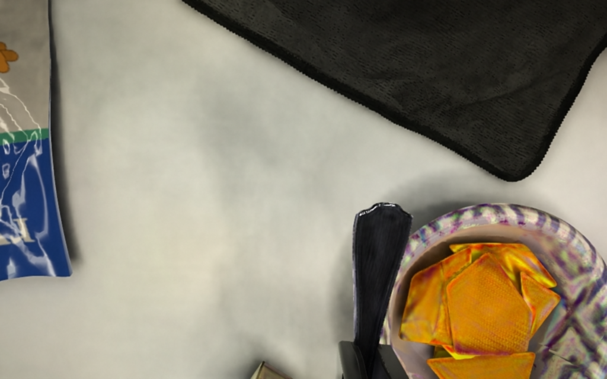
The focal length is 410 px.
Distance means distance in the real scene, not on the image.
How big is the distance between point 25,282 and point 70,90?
0.417ft

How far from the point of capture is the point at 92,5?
250 mm

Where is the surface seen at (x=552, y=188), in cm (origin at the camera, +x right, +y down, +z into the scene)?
(16.3, -0.1, 27.1)

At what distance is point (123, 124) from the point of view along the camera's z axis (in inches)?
10.18

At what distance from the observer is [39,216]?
0.242m

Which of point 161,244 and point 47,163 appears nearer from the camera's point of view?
point 47,163

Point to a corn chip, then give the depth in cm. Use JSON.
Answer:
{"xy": [420, 317], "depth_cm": 25.7}

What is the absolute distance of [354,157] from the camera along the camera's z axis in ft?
0.870

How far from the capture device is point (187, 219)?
26.7 centimetres

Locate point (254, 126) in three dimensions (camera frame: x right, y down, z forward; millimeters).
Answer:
(-31, -40, 261)

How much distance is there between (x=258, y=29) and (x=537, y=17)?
0.559 feet

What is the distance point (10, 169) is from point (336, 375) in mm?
212

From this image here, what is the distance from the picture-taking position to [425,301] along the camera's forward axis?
0.839 ft

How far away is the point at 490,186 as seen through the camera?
0.886 ft

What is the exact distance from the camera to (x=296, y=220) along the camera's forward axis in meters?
0.269

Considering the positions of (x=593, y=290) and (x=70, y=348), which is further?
(x=70, y=348)

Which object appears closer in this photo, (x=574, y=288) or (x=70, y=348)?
(x=574, y=288)

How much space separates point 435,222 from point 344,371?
0.405 feet
